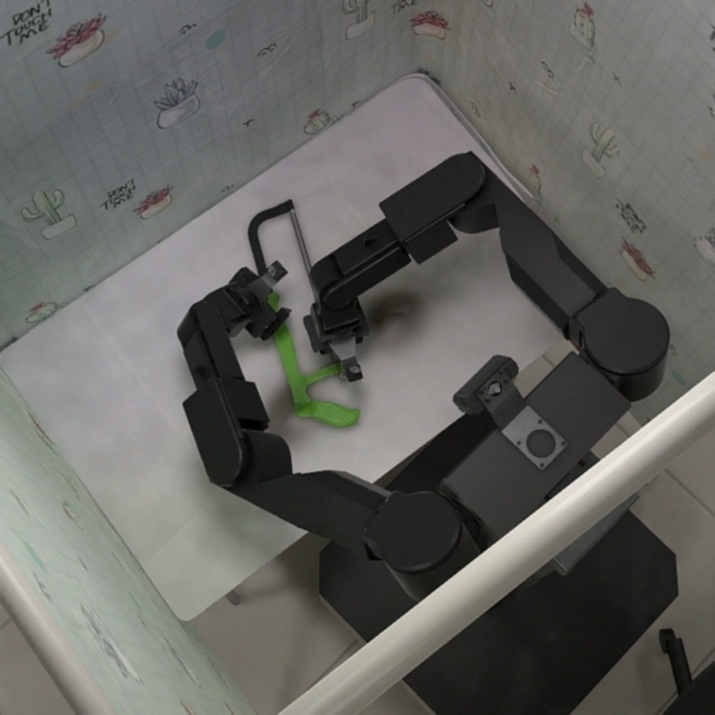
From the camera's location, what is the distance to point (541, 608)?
8.232 feet

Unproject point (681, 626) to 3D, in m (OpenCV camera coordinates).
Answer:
(0.756, 0.626, 2.748)

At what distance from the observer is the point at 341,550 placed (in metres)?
2.54

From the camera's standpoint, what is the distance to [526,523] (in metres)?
0.82

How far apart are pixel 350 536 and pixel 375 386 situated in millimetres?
529

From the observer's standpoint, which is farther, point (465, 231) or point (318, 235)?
point (318, 235)

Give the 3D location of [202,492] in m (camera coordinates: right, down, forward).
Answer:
(-0.272, 0.238, 2.072)

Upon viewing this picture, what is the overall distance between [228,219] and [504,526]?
3.040 feet

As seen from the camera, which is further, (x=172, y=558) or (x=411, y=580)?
(x=172, y=558)

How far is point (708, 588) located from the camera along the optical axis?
2.77 metres

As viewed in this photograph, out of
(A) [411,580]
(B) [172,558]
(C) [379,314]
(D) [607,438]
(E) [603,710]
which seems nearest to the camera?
(A) [411,580]

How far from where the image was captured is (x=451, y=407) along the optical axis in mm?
2123

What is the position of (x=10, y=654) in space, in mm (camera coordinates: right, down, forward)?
(-795, 682, 2703)

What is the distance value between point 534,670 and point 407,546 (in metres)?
1.05

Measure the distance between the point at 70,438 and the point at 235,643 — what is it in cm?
84.2

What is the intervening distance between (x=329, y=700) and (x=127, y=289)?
149.8 centimetres

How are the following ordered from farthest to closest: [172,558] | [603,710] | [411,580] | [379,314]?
[603,710] > [379,314] > [172,558] > [411,580]

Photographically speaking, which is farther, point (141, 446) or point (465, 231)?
point (141, 446)

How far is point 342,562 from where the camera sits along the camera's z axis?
252.8 cm

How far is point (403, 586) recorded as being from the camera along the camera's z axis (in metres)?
1.60

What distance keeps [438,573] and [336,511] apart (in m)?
0.19

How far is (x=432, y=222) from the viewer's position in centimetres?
179.8

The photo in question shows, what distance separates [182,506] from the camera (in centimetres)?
206.4
